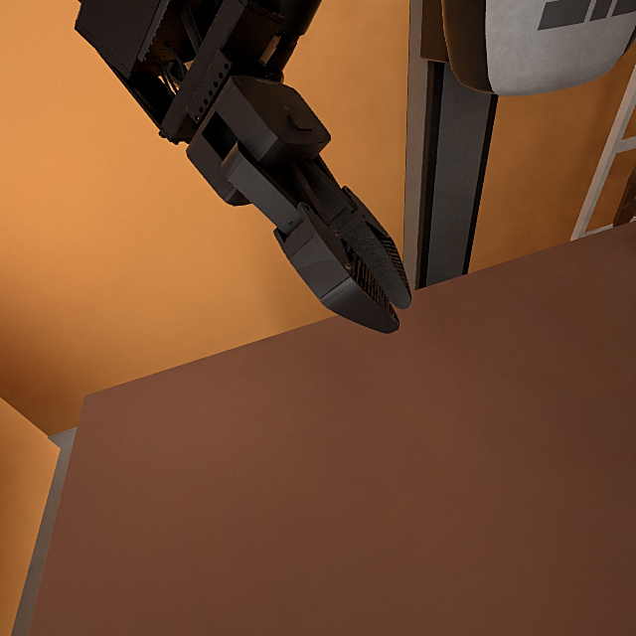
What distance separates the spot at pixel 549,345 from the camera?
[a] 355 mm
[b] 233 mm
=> [a] 355 mm
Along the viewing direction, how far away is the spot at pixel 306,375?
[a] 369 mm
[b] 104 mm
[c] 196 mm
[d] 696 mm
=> [a] 369 mm
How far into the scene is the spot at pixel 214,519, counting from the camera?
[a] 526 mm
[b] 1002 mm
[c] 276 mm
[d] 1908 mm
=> [c] 276 mm
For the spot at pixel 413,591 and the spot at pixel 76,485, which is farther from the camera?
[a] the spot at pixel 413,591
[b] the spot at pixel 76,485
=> [b] the spot at pixel 76,485
